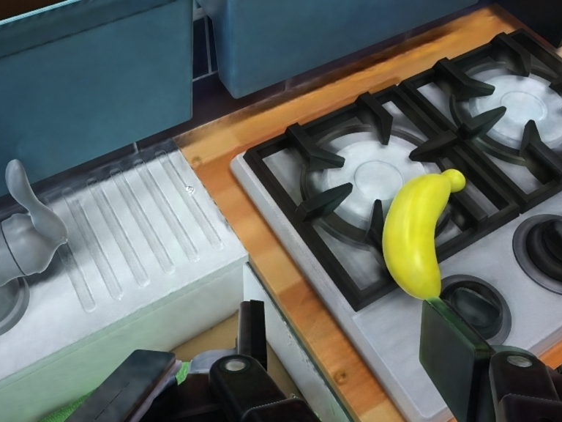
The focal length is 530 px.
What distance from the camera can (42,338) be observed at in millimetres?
319

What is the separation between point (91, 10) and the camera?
24.7 cm

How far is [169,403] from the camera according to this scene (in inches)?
4.18

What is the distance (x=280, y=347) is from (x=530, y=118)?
0.847 feet

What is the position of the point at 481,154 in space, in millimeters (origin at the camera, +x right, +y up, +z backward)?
(143, 41, -385)

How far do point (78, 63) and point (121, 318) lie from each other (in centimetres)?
15.5

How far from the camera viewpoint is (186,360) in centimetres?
41.3

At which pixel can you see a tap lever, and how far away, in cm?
(36, 244), 29.3 cm

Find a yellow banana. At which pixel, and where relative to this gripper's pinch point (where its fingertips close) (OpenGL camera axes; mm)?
[413,277], offset (53, -1, -124)

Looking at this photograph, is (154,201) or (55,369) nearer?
(55,369)

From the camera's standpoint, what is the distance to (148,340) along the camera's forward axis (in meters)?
0.384

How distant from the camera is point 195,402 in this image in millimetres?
112

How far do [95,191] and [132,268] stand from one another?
2.82 inches

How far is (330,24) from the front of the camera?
0.362 m

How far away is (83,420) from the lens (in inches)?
3.58

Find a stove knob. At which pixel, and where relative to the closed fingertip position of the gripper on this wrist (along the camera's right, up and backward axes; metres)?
(546,247), offset (0.148, 0.012, -0.171)

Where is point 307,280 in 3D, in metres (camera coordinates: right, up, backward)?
(0.017, -0.045, -0.349)

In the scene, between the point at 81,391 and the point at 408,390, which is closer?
the point at 408,390

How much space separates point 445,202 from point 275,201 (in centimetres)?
11.2
